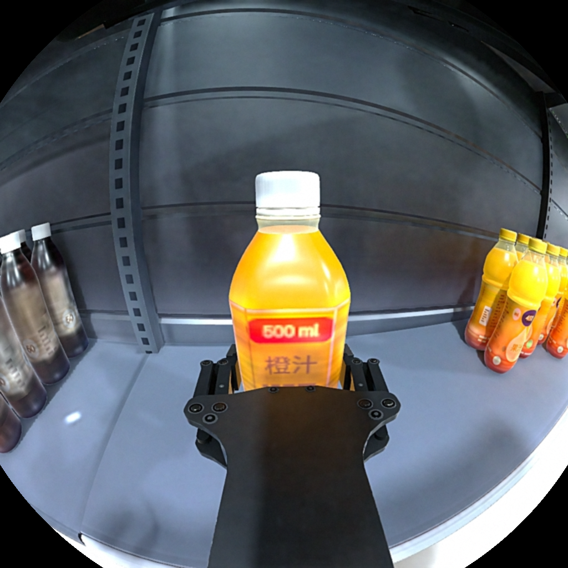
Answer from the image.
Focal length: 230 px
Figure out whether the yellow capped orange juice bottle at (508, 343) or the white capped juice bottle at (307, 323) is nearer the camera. Measured from the camera, the closer of the white capped juice bottle at (307, 323) and the yellow capped orange juice bottle at (508, 343) is the white capped juice bottle.
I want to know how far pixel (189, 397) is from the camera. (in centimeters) Seen from the camera, pixel (189, 397) lies at a depth of 23.7 cm.
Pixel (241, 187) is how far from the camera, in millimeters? From where the picture was taken, pixel (241, 187) is about 260 mm away.
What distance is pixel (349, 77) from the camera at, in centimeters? In camera coordinates, pixel (349, 77) has a depth of 21.2 cm.
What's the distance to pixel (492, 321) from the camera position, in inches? Relative to the camera, pixel (492, 321) sits at a depth of 10.5 in.
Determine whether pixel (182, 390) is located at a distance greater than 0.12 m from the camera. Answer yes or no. yes
